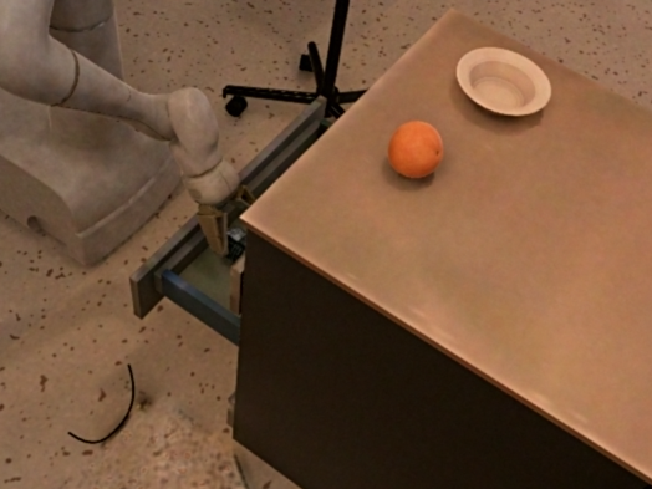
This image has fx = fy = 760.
Question: Quick check: width of the orange fruit near (424, 149)?
Answer: Around 0.08 metres.

Question: The black wheeled furniture near (233, 106) and the orange fruit near (424, 149): which of them is farther from the lens?
Answer: The black wheeled furniture.

Question: Where along the depth axis is the white bowl near (503, 75), counting from the camera?
Answer: Around 1.26 metres.

Question: Determine the distance from the white bowl near (503, 75) to the orange fruit near (424, 149).
Answer: Around 0.30 metres.

